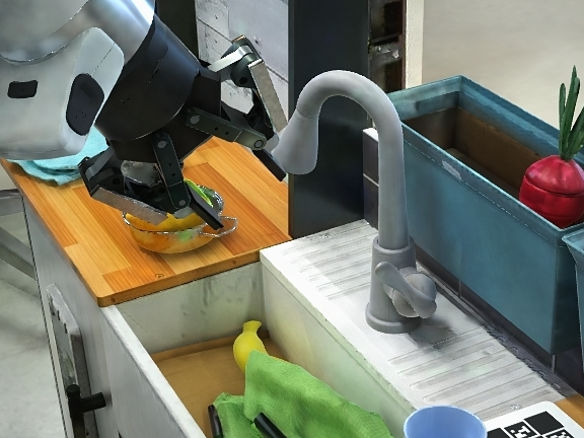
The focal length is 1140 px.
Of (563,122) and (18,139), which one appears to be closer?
(18,139)

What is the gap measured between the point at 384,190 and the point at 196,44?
509mm

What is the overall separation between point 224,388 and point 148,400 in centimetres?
10.4

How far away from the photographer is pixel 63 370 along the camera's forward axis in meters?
1.303

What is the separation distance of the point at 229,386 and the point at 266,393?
6.7 cm

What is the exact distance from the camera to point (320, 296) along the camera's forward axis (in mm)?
1010

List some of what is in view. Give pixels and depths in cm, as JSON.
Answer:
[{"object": "grey tap", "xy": [420, 293], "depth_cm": 89.7}, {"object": "gray faucet", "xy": [304, 143], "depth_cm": 93.6}, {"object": "red radish", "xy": [546, 196], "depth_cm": 82.6}]

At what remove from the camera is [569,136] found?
82.5 centimetres

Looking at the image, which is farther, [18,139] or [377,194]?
[377,194]

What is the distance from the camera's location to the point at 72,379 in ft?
4.311

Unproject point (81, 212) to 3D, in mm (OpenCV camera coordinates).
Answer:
(-217, -7, 1170)

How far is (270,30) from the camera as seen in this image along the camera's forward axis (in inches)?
45.48

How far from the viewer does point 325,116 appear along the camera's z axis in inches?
41.57

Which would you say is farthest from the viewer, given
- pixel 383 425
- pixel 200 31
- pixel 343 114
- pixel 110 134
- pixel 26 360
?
pixel 26 360

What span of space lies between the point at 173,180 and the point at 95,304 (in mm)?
358

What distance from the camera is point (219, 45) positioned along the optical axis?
1285mm

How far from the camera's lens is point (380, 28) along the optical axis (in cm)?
236.4

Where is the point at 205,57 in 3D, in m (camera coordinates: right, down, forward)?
(-0.102, -0.190, 1.333)
